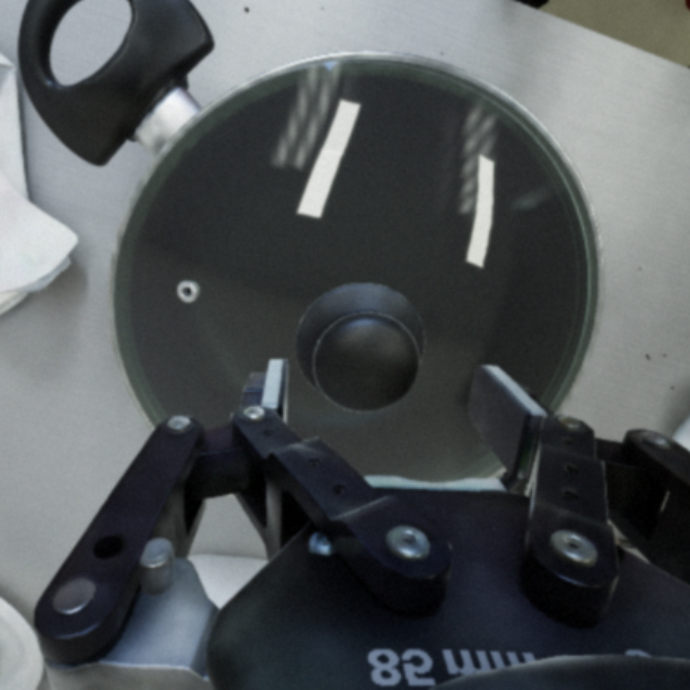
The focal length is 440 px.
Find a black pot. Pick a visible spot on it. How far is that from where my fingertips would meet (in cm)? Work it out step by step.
Where the fingertips would meet: at (376, 378), depth ~ 17.0 cm
Black pot: at (164, 36), depth ~ 18.2 cm
Forward = object depth - fingertip depth = 18.2 - 17.0 = 1.2 cm
Right of the fingertips ~ -8.5 cm
Down from the fingertips ~ -13.9 cm
Total distance = sqrt(forward**2 + right**2 + down**2) = sqrt(1.2**2 + (-8.5)**2 + (-13.9)**2) = 16.3 cm
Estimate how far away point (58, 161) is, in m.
0.296
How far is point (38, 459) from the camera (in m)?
0.380
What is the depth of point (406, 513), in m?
0.075
